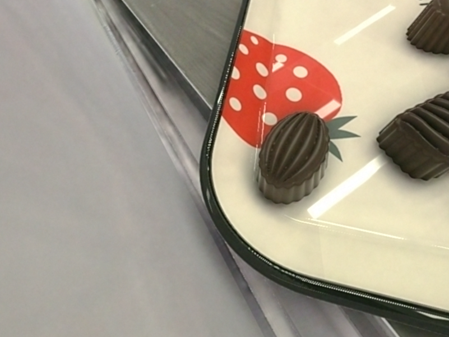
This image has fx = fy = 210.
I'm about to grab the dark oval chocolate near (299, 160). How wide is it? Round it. 3 cm
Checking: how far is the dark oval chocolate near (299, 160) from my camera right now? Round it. 7 cm
